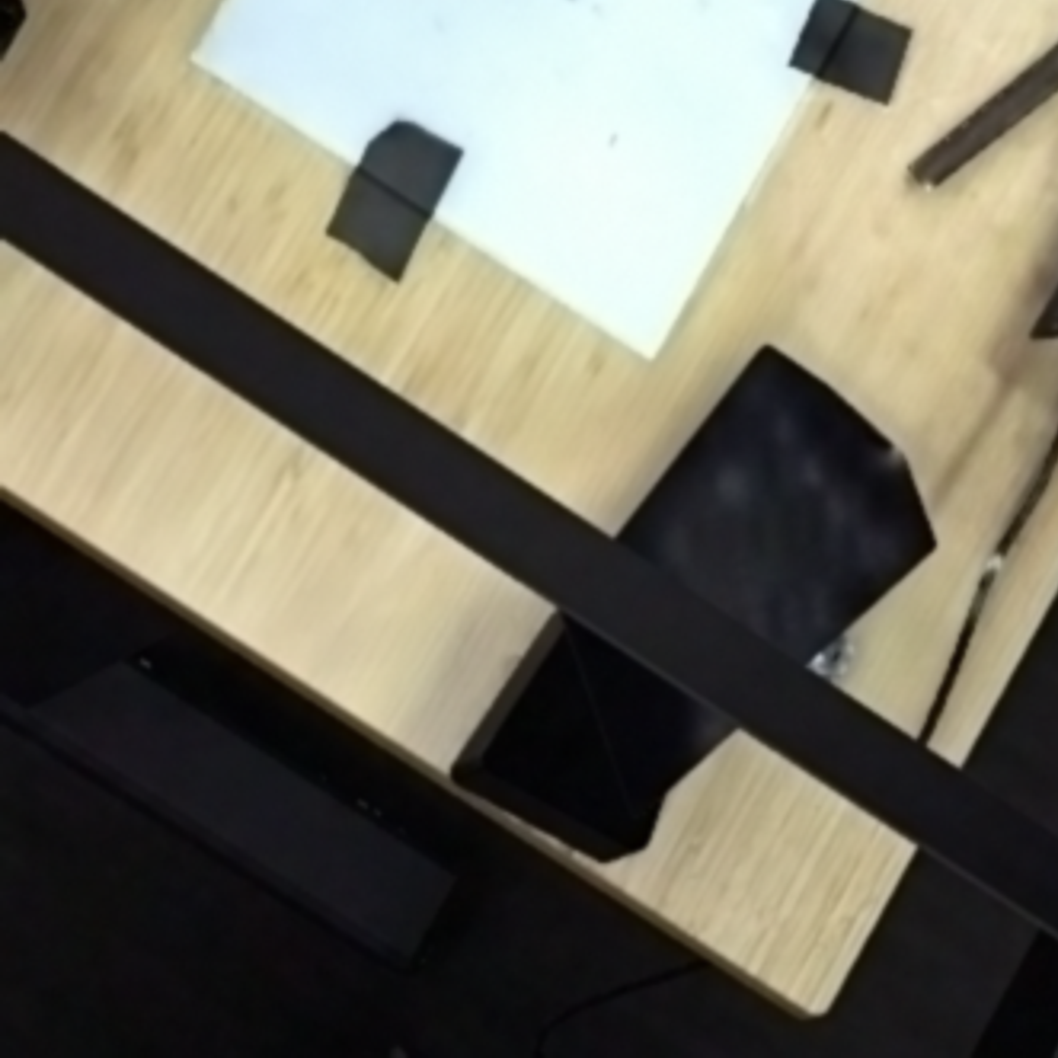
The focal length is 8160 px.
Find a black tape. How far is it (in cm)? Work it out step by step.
Position in the image: (378, 206)
Edge pixels: (361, 255), (424, 128)
Apparent size = √((424 - 361)² + (255 - 128)²) = 142 px
Actual size ≈ 7.9 cm
Distance from the camera = focal length · actual size / apparent size = 8160 · 7.9 / 142 = 454.0 cm
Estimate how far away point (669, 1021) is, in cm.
514.7
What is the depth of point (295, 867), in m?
5.04
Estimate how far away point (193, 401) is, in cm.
431.3
